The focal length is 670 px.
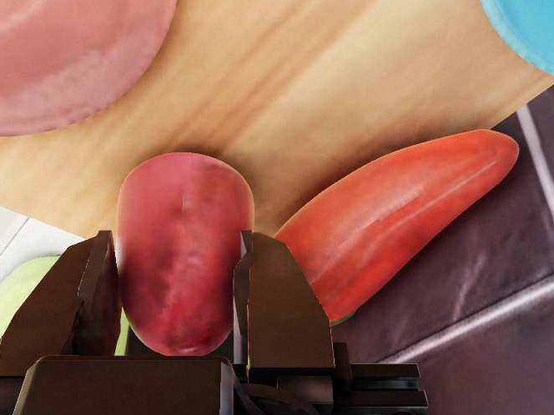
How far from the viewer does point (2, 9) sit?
0.443 ft

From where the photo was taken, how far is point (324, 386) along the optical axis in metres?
0.117

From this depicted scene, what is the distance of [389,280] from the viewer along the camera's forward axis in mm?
175

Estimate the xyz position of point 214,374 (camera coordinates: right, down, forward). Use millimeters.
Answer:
(-8, 22, 89)

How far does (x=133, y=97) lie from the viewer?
160mm

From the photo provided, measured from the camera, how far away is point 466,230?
0.530ft

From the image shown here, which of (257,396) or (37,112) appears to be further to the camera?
(37,112)

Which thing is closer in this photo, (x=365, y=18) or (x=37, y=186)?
(x=365, y=18)

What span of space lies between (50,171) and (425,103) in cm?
10.1

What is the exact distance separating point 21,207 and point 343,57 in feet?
0.343

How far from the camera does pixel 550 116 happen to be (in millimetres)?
155

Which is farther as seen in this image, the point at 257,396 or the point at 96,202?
the point at 96,202

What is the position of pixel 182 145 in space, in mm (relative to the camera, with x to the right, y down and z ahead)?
(-25, -16, 173)

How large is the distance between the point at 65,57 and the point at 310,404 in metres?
0.088

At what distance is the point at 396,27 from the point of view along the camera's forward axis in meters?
0.146

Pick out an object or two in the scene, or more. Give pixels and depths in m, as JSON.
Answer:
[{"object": "red chili pepper", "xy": [365, 247], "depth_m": 0.162}]

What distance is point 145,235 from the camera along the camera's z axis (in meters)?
0.155
